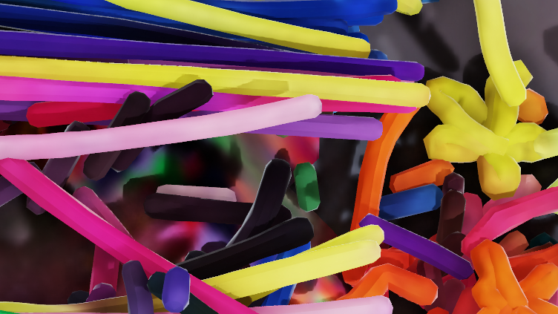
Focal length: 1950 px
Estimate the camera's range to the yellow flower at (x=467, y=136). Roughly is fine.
54 centimetres
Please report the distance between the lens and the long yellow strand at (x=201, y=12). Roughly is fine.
50 centimetres
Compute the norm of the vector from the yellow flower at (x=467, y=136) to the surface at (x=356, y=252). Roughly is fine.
10 centimetres
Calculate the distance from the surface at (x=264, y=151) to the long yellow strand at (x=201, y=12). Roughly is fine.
5 centimetres
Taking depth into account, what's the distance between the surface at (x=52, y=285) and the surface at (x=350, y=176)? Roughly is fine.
10 centimetres
